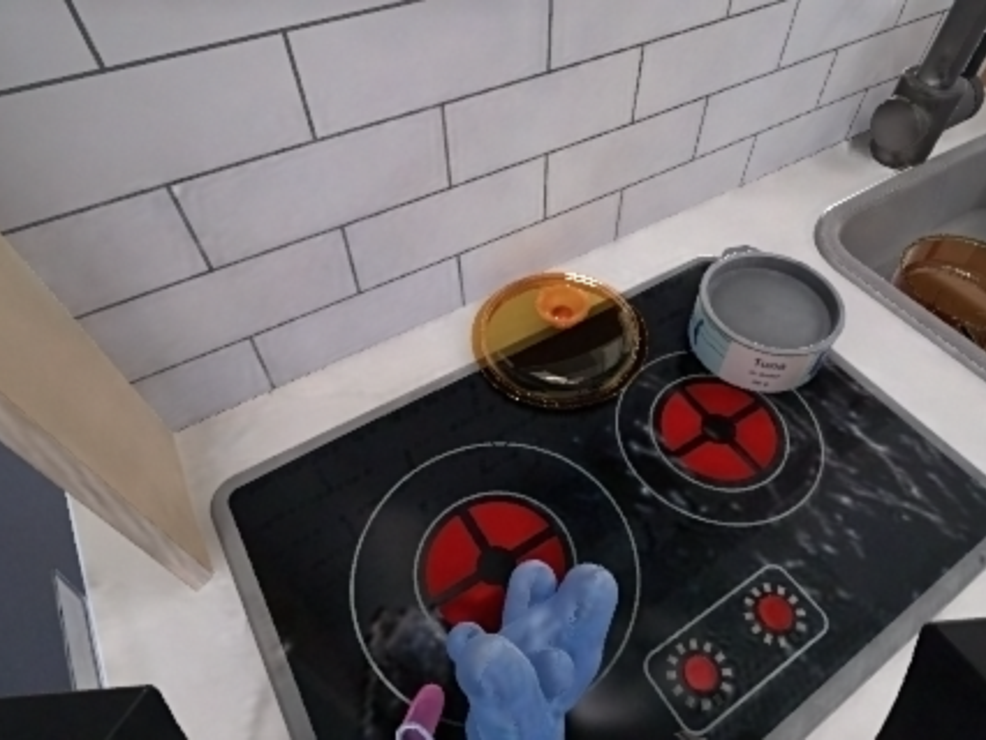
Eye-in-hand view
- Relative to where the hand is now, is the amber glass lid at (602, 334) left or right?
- right
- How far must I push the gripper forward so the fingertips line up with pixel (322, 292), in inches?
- 6.3 in
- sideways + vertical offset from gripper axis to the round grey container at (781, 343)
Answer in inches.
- right: 4.2 in; up: 2.0 in
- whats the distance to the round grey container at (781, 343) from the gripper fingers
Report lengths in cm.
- 19.9 cm
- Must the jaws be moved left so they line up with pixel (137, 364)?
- yes
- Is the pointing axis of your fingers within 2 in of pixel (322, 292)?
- no
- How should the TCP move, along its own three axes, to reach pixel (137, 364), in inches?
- left: 6.2 in; up: 2.1 in; forward: 5.0 in
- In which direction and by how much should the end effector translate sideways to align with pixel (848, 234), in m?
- right: 0.192 m
